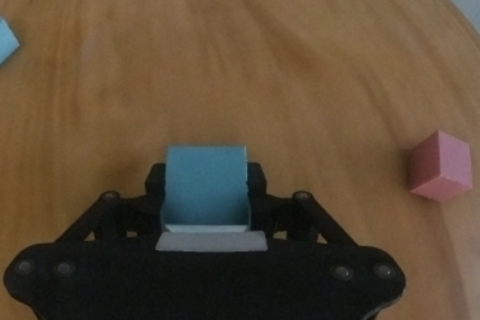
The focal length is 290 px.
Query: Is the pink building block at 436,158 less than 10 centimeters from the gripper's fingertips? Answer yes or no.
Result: no
